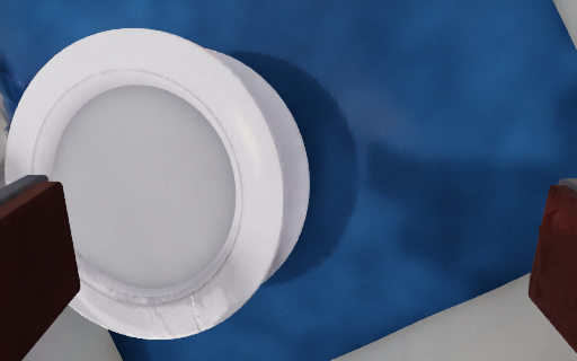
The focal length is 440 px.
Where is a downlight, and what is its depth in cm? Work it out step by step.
Pixel: (209, 173)
Opposite edges: (78, 40), (224, 320)
Apparent span = sqrt((224 - 78)**2 + (320 - 40)**2) = 316 px
True span ~ 12.1 cm
Depth = focal length * true span / apparent span = 440 * 12.1 / 316 = 16.8 cm
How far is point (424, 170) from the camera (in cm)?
21.2
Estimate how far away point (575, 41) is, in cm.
19.0
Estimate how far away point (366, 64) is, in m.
0.214
